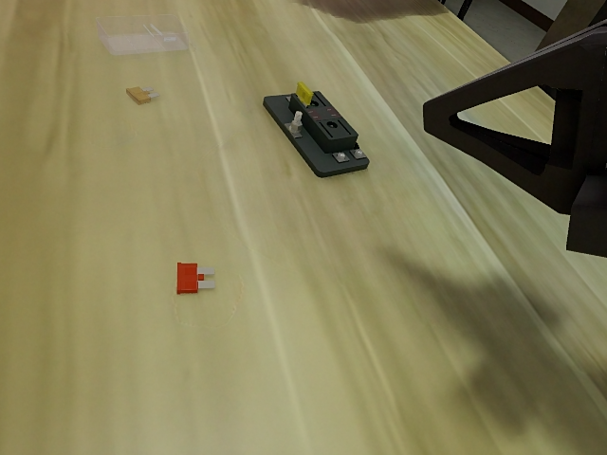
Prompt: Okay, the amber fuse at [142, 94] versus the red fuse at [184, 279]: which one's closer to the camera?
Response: The red fuse

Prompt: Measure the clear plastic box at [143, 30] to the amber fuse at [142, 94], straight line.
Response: 10.9 centimetres

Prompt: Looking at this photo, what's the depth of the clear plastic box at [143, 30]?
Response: 38.5 centimetres

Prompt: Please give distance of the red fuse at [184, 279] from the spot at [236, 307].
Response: 3.1 centimetres

